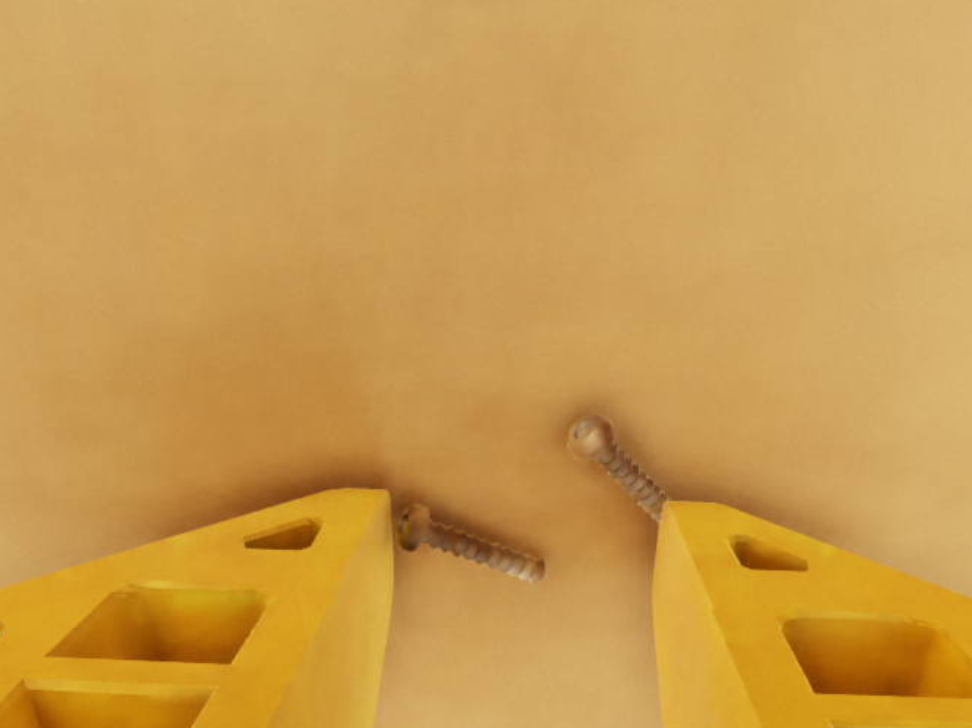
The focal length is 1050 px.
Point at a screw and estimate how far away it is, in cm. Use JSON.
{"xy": [437, 535], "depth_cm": 9.5}
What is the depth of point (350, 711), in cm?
8.2
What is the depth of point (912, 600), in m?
0.074
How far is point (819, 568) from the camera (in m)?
0.079
